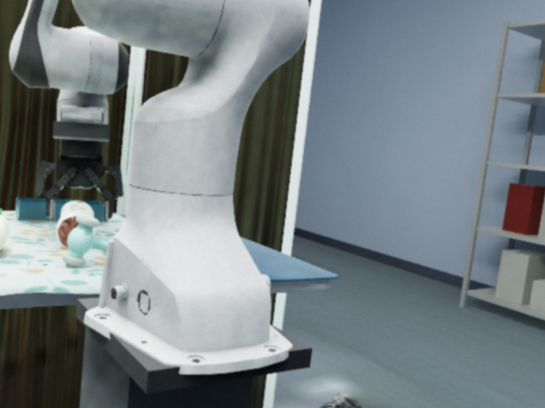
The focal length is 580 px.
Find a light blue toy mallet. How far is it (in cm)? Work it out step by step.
Position in the image: (76, 245)
Endpoints: (79, 266), (96, 218)
Apparent size = √((96 - 79)² + (266 - 218)²) = 51 px
True size ≈ 7.3 cm
Distance = focal length × true size / apparent size = 580 × 7.3 / 51 = 83.0 cm
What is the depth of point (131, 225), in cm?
58.0
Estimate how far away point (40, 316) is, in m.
1.66
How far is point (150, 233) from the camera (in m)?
0.56
